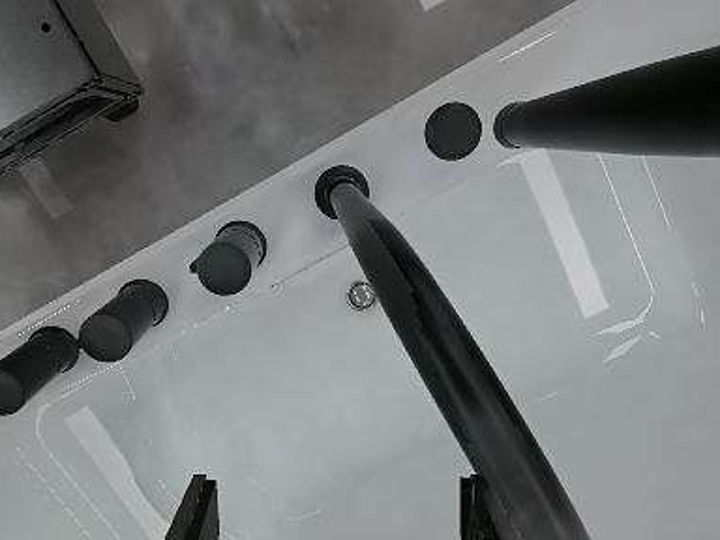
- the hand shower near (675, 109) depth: 130 millimeters
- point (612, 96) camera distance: 159 millimeters
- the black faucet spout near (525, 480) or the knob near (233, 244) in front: The black faucet spout
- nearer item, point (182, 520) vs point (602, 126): Point (182, 520)
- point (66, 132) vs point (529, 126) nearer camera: Point (529, 126)
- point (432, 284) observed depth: 177 millimeters
